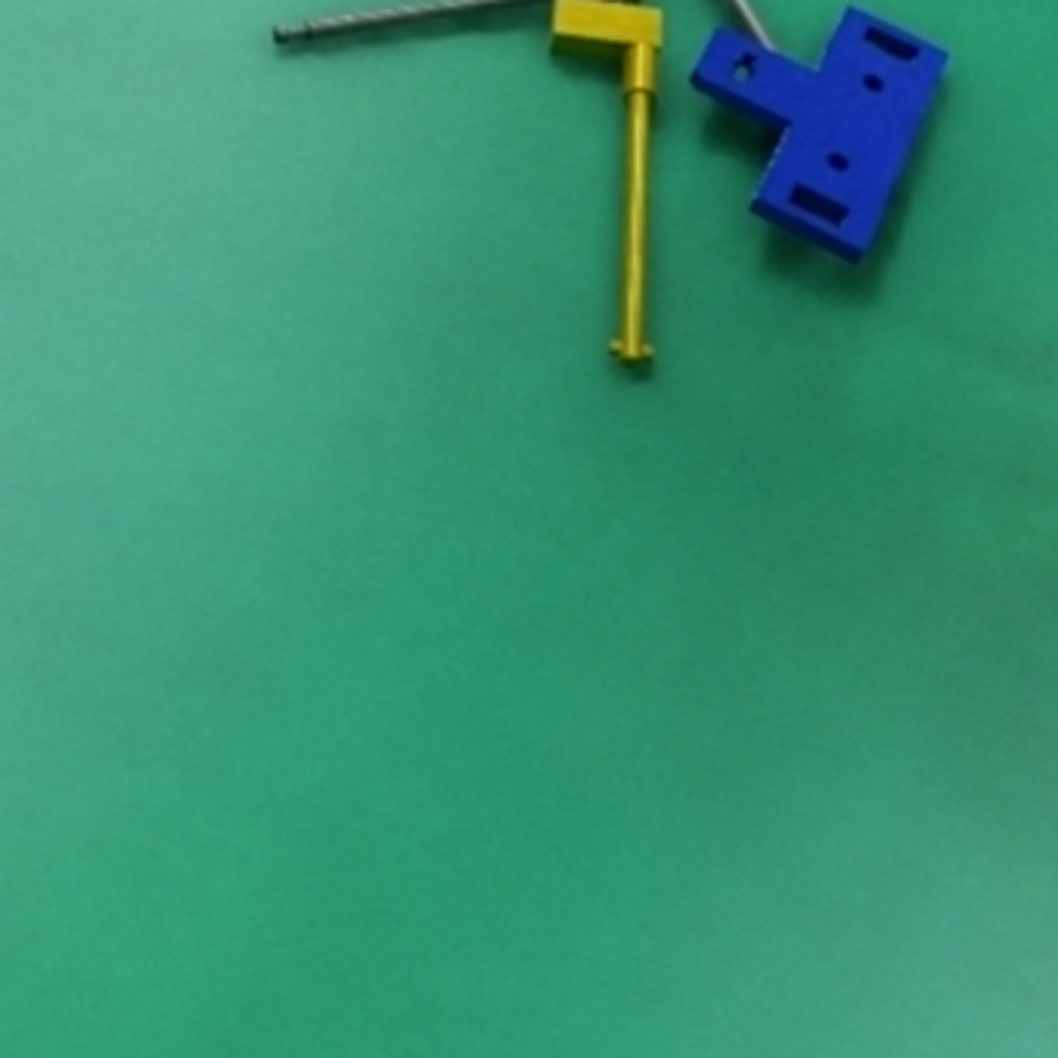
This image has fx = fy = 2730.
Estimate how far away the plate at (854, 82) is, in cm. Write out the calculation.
True size ≈ 6.6 cm
Edges: (701, 58), (905, 160)
Apparent size = √((905 - 701)² + (160 - 58)²) = 228 px
Distance = focal length × true size / apparent size = 2730 × 6.6 / 228 = 79.0 cm
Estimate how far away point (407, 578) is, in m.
0.697
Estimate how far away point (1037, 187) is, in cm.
80.6
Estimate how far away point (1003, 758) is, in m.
0.676
